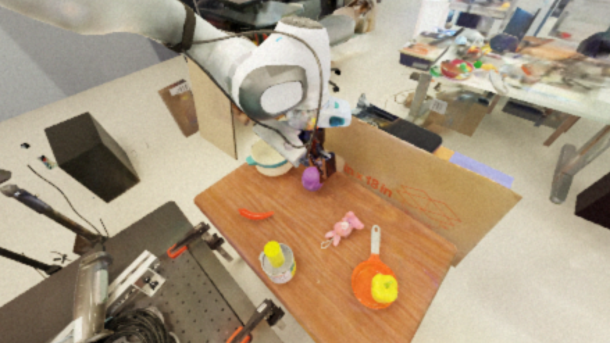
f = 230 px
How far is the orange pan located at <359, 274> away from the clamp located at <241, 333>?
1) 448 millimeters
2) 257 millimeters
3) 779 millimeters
2) 257 millimeters
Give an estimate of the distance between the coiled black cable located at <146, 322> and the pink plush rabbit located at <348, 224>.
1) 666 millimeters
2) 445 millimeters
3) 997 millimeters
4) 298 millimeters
2) 445 millimeters
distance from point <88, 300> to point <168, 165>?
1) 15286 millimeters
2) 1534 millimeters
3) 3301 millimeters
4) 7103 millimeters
2) 1534 millimeters
